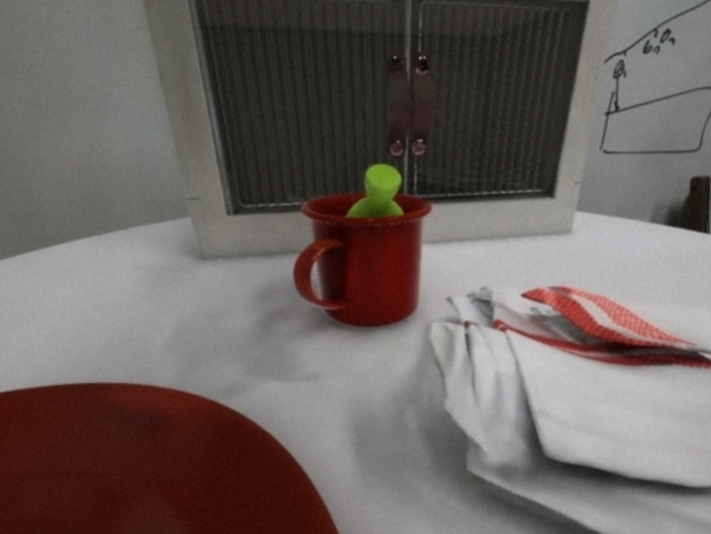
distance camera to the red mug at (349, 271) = 0.25m
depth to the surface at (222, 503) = 0.13m
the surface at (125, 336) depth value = 0.28m
